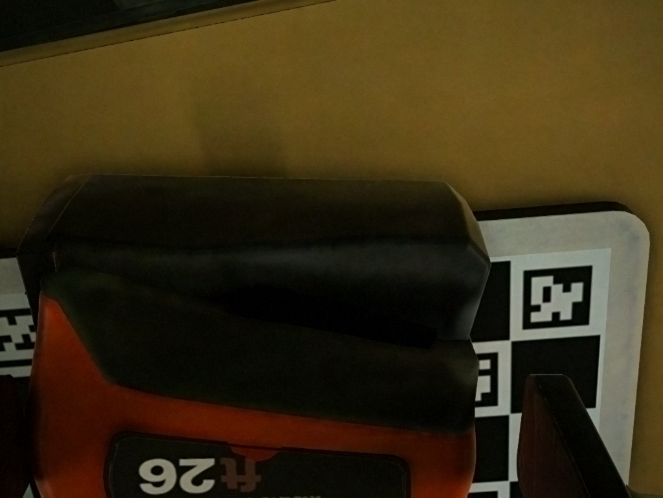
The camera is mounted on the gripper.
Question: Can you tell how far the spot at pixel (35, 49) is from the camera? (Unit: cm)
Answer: 17.3cm

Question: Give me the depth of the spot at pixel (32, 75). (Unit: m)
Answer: 0.156m

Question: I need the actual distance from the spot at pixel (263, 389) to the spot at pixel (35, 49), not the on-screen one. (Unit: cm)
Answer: 9.9cm

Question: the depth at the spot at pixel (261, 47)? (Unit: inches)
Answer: 6.1in

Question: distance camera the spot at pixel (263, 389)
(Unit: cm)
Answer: 12.3cm

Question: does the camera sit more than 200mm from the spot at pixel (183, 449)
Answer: nope

